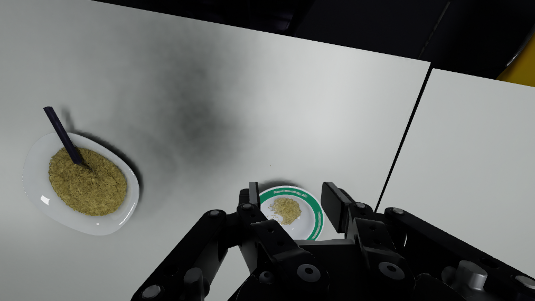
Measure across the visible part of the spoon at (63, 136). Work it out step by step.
True span ≈ 12.8 cm
Edges: (44, 107), (84, 168)
Span in pixels = sqrt((84 - 44)^2 + (168 - 107)^2) = 73 px
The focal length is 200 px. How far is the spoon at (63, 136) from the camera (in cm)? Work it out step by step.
Depth = focal length * true span / span in pixels = 200 * 12.8 / 73 = 35.1 cm
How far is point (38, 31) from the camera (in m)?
0.355
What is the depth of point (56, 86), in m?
0.383
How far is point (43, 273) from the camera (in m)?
0.523
